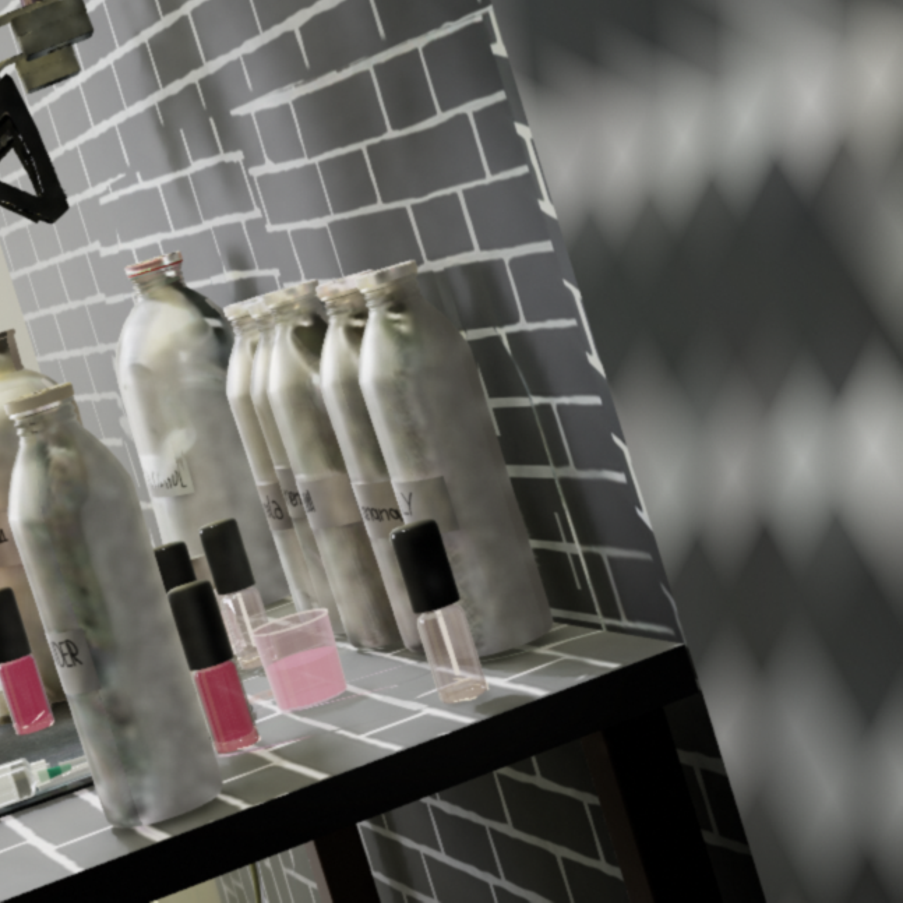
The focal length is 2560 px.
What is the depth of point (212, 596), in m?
1.333
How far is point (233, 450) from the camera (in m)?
1.781
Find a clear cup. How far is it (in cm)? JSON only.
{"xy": [316, 674], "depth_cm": 138.9}
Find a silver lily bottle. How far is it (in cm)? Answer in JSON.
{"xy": [438, 437], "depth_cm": 135.8}
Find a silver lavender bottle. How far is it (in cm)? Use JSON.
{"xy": [76, 577], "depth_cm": 121.2}
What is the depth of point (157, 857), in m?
1.184
